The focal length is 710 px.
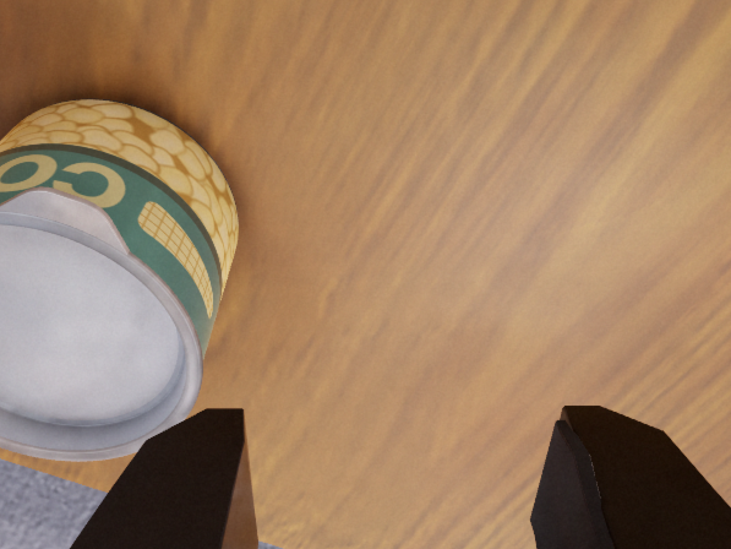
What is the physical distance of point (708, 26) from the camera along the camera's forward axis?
0.526 ft

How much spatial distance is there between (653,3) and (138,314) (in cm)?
13.0

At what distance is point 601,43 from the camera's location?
0.534ft

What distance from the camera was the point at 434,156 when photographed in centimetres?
17.9

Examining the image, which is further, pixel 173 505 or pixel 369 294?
pixel 369 294

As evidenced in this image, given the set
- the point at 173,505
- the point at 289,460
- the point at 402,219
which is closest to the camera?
the point at 173,505

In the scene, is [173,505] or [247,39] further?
[247,39]

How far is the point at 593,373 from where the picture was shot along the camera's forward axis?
0.221 m

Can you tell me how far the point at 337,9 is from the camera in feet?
0.521

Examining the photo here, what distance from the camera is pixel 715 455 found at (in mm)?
242

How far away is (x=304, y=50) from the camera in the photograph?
164 millimetres

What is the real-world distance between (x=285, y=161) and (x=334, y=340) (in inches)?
2.38

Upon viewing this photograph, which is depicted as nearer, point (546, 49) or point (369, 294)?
point (546, 49)

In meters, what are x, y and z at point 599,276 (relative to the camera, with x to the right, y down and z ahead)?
(0.066, 0.001, 0.200)

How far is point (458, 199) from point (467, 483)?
0.378ft

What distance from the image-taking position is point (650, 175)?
7.16 inches

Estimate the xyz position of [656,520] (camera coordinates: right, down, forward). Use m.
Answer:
(0.030, 0.025, 0.073)

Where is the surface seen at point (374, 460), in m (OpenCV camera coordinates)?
(0.003, 0.064, 0.245)

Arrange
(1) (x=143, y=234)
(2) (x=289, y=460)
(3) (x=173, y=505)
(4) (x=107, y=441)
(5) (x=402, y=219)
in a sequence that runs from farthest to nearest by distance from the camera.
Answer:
(2) (x=289, y=460), (5) (x=402, y=219), (4) (x=107, y=441), (1) (x=143, y=234), (3) (x=173, y=505)

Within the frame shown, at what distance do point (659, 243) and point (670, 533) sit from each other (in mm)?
136

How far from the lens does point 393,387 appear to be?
0.740ft

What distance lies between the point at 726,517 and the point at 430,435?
0.551 feet

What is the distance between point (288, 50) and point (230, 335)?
8.9cm
